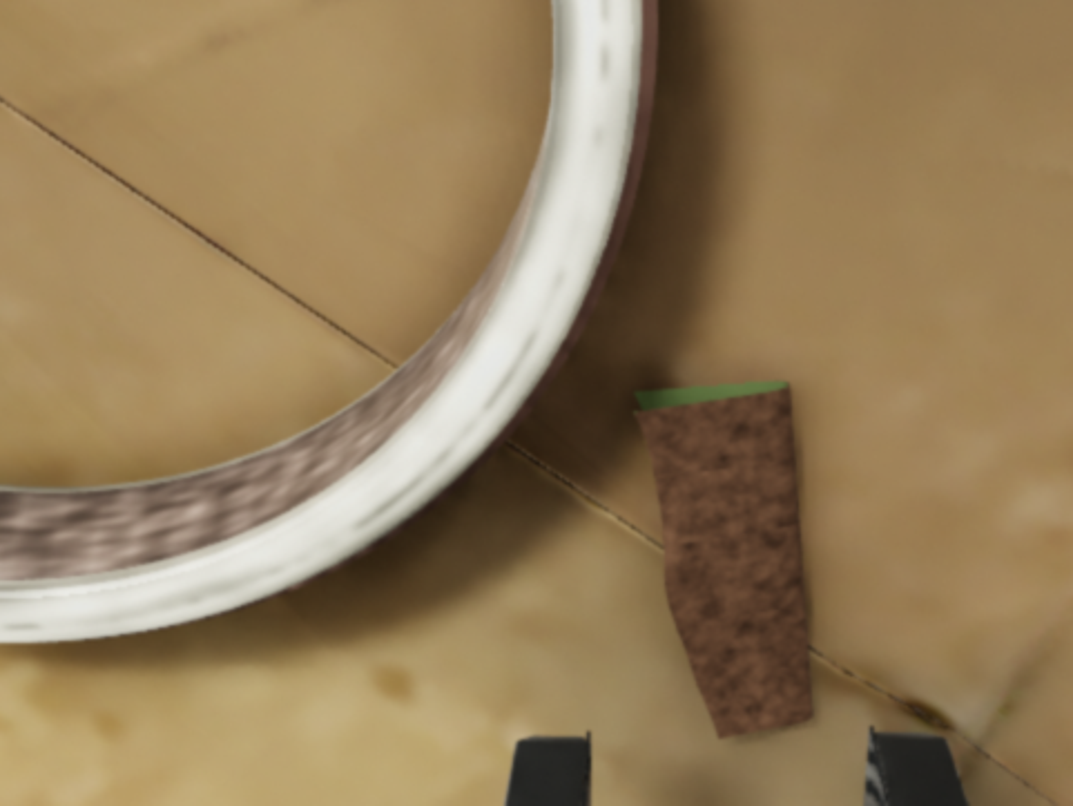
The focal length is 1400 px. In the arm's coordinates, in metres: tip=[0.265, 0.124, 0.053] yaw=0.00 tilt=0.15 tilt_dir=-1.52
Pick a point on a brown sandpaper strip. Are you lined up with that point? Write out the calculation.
Brown sandpaper strip: at (730, 583)
Going straight down, the gripper lands at: (715, 603)
Gap right in the picture: about 0.002 m
Gap up in the picture: about 0.003 m
Picture right, in the arm's axes = (cos(yaw), sin(yaw)) = (cos(0.00), sin(0.00)) = (1.000, 0.000)
Picture up, in the arm's axes = (-sin(yaw), cos(yaw)) = (0.000, 1.000)
Move = gap right * picture right + gap up * picture up = 0.002 * (1.000, 0.000) + 0.003 * (0.000, 1.000) = (0.002, 0.003) m
New position = tip + move = (0.265, 0.124) + (0.002, 0.003) = (0.267, 0.127) m
Distance to move = sqrt(0.002^2 + 0.003^2) = 0.004 m
Lined up (within 0.02 m)? 0.004 < 0.02, so yes
